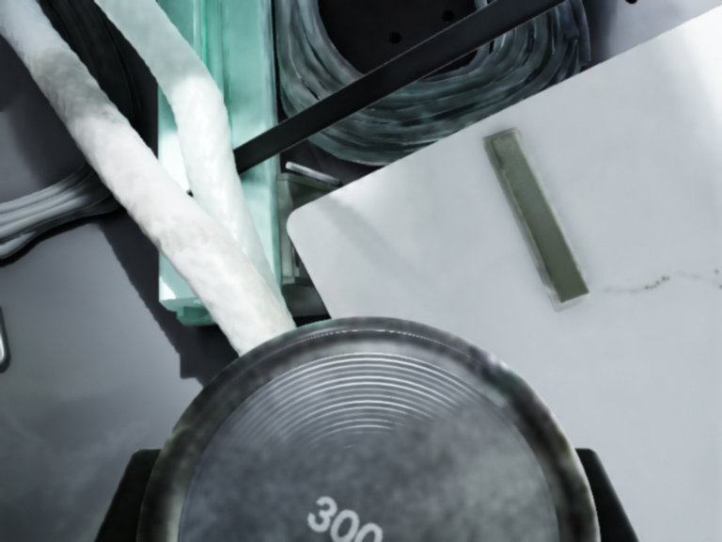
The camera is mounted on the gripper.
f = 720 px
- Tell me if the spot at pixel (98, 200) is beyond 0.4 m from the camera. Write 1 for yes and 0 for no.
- 0
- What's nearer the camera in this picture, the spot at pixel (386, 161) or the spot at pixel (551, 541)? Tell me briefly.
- The spot at pixel (551, 541).
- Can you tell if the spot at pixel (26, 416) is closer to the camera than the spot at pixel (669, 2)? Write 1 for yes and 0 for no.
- 1
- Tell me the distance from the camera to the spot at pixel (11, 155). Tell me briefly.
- I'd say 0.297 m.
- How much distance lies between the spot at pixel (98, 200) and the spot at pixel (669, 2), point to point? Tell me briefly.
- 0.254 m
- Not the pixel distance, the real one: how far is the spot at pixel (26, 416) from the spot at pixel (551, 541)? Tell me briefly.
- My estimate is 0.235 m.
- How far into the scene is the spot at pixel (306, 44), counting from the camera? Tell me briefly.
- 0.284 m, roughly.
